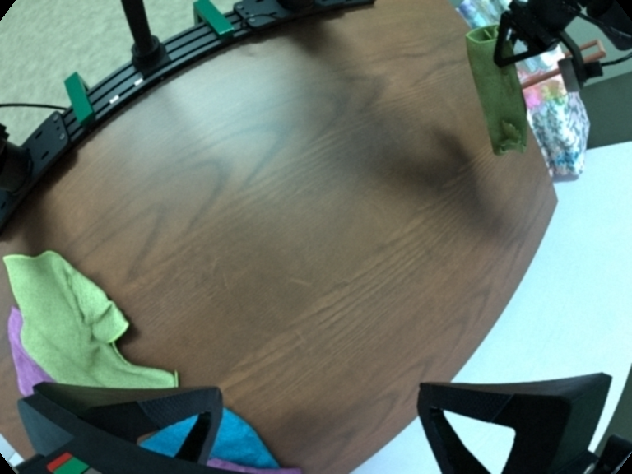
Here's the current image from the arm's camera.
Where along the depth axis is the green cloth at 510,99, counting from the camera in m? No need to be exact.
0.27 metres from the camera.
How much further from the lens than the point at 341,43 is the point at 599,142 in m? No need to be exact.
About 0.23 metres further away.
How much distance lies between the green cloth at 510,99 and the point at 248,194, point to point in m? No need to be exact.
About 0.40 metres apart.
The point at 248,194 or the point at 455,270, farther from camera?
My answer is the point at 455,270.
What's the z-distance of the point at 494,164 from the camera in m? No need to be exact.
0.48 metres or so.
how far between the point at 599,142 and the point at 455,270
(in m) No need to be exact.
About 1.08 metres, straight-line.
